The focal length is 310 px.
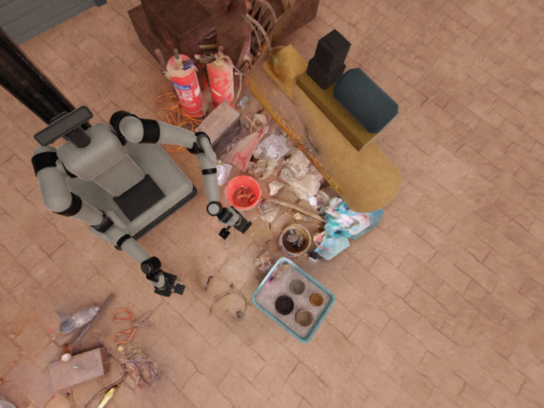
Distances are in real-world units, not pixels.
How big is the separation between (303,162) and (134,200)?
87.8cm

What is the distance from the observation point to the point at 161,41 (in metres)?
1.67

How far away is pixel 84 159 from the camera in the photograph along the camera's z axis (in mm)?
1068

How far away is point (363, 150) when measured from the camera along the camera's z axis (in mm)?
1433

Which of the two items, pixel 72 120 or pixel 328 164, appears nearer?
pixel 72 120

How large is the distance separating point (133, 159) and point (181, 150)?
0.956ft

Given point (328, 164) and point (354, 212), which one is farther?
point (354, 212)

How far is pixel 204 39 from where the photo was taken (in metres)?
1.56

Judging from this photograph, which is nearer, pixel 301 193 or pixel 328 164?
pixel 328 164

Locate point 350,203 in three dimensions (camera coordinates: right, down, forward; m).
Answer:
(0.388, -0.002, 1.517)

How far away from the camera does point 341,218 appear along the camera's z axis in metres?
1.63

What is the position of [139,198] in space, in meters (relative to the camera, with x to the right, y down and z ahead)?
(-0.631, -0.026, 1.467)

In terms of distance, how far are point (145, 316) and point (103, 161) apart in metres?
0.80

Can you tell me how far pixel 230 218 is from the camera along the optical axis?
4.481 feet

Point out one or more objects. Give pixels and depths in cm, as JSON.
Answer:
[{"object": "brown cup", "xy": [300, 314], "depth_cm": 143.3}, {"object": "red plastic bucket", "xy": [232, 184], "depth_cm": 162.6}, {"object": "yellow gas tank", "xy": [321, 99], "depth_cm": 140.9}, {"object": "red fire extinguisher", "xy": [216, 70], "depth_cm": 146.9}]

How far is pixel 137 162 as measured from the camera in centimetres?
152.4

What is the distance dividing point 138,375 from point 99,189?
885mm

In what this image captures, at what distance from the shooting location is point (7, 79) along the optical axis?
84.1 cm
